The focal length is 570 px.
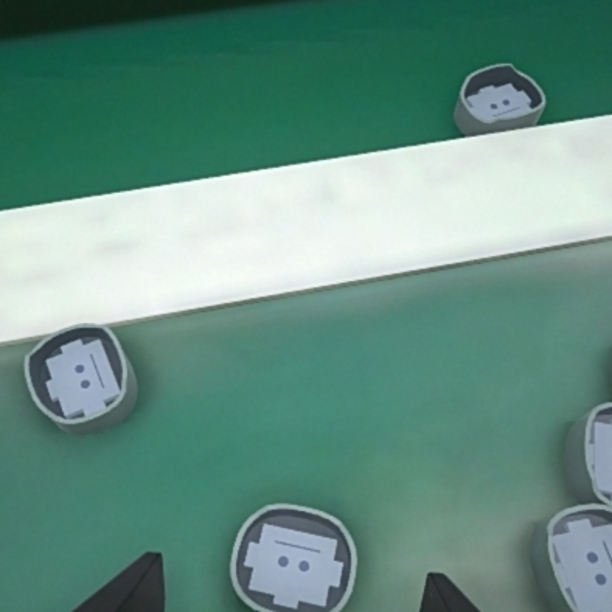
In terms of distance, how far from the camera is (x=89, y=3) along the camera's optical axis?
10.14 inches

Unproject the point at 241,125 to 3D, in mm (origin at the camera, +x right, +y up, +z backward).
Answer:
(-24, 63, -223)

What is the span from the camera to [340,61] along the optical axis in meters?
0.24

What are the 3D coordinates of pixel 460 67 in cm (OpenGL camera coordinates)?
(5.9, 8.8, -24.2)

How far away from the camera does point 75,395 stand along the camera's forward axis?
0.488ft

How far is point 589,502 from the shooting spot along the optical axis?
0.456ft

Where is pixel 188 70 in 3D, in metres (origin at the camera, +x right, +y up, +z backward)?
(-0.046, 0.087, -0.237)

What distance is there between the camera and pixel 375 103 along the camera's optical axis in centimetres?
23.0

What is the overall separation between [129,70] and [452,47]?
12.6 centimetres

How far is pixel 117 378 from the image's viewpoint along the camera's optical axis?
0.506 ft

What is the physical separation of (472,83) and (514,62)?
0.108 feet

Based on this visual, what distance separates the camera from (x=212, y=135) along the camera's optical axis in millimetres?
219

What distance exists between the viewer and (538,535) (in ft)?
0.44

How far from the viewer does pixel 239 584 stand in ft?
0.41
